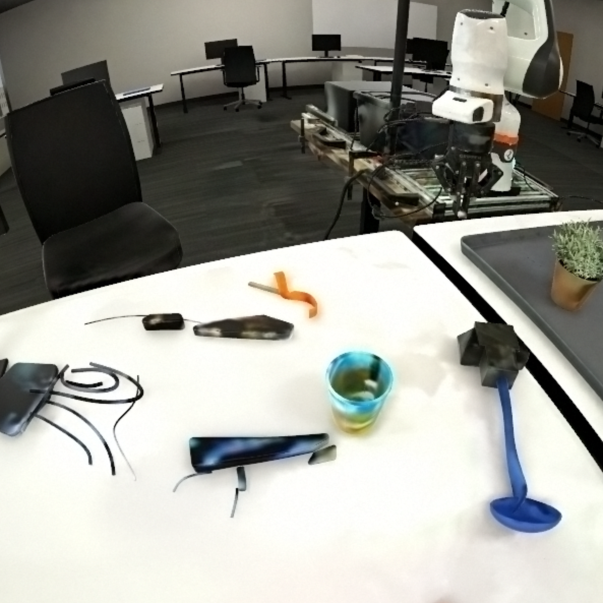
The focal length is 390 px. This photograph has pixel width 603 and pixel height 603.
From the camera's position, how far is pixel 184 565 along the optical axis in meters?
0.308

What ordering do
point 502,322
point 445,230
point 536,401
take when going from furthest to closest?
1. point 445,230
2. point 502,322
3. point 536,401

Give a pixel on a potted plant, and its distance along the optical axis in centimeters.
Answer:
(582, 282), 52.3 centimeters

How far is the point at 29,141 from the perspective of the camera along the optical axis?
1.137 m

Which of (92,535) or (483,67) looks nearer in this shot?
(92,535)

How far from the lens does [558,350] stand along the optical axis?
1.671 feet

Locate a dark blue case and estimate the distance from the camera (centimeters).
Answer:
(223,450), 39.7 centimeters

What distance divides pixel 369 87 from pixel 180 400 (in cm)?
152.7

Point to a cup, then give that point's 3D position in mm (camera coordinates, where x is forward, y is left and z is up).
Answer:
(364, 389), at (457, -77, -106)

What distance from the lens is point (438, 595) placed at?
277 millimetres

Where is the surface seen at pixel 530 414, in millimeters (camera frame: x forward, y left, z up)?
(434, -302, -142)

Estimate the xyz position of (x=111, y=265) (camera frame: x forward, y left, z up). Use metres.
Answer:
(1.174, 0.624, 0.126)

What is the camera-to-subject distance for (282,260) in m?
0.722

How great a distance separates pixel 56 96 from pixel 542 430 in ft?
5.803

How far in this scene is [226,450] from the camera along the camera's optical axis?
0.397 metres

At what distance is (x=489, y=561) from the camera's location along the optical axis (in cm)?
29.6

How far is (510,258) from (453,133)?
29.5 cm

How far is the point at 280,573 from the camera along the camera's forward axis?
0.306 m

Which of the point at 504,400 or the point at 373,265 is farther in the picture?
the point at 373,265

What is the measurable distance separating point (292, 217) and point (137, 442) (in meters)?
2.225
